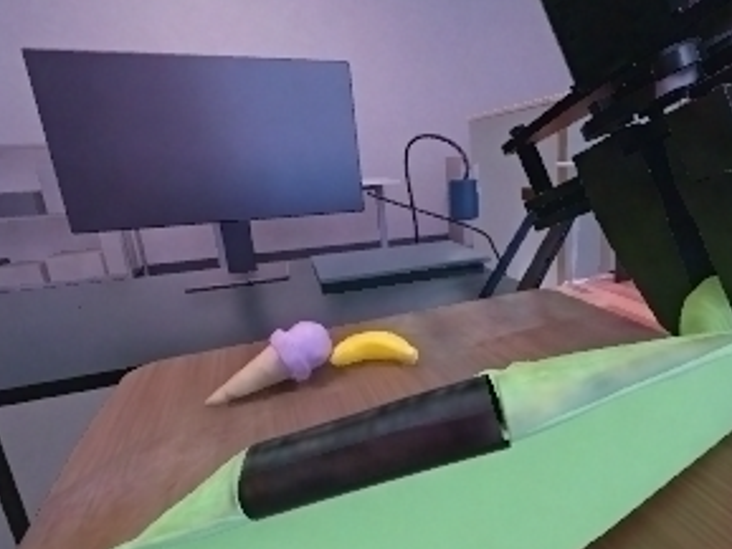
Operator: I want to know how far the green cloth at <510, 459> is from the camera. Tell me briefly.
Robot: About 133 millimetres from the camera.
Operator: Check whether the distance from the camera to the yellow banana at <366, 345> exceeds 600 millimetres.
Robot: no
Operator: Measure how far the yellow banana at <366, 345> and the green cloth at <510, 459> are from each other. Tell me briefly.
Robot: 243 millimetres
Operator: What's the straight distance from the surface at <507, 378> over to the surface at <376, 522>? Tell me briefly.
Robot: Roughly 67 millimetres in a straight line.
Operator: What's the distance from my viewpoint to the surface at <122, 82>? Tell me briefly.
Robot: Around 985 millimetres.
